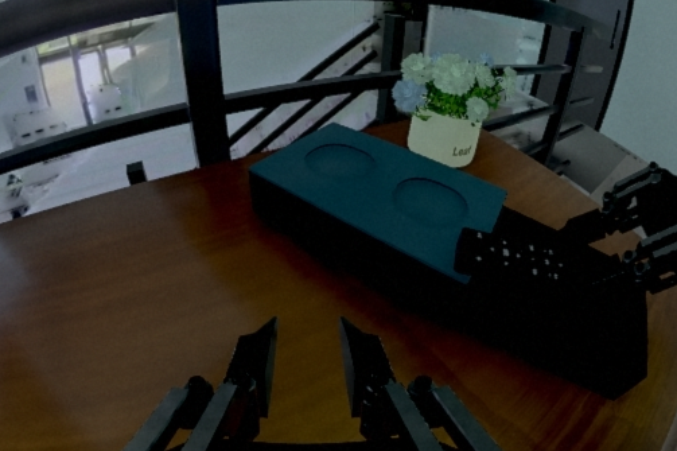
Operator: how much left or right till im lined up with the black remote control at (482, 247)
Robot: 12.0 cm to the right
Operator: How big is the sideways gap from the hand to the white pot at (455, 109), and which way?
Robot: 21.8 cm to the right
Operator: How far ahead of your fingertips is the black remote control at (482, 247), counting only the way the gripper faces?
Robot: about 5.2 cm
Operator: How far left or right, up or down, and forward or back must the fingertips move to reach the spot at pixel (505, 346)?
Robot: 16.6 cm to the right, 7.5 cm down and 6.4 cm forward
Operator: From the hand camera, give the white pot at (455, 109)'s vertical offset from the gripper centerline.
Robot: 15.4 cm up
Operator: How far does the spot at pixel (481, 327) sit from the gripper fingertips?
Robot: about 17.3 cm
Operator: How far is the spot at pixel (469, 298) from the end of the gripper fingers?
Robot: about 15.0 cm
